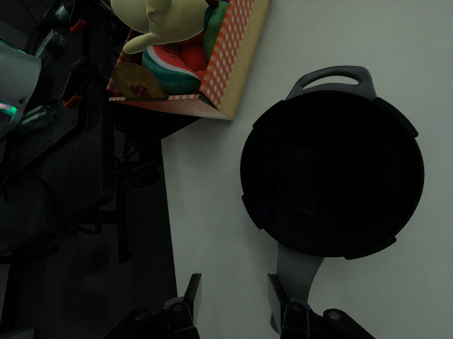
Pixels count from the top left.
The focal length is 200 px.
In the gripper's camera frame, the direction toward the black saucepan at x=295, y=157 is up.
Only counting the approach direction, the red checkered basket at x=213, y=103 is forward of the fingertip plane by 5.7 centimeters.
Depth-wise, along the approach, the black saucepan lies in front of the fingers by 5.7 centimeters.
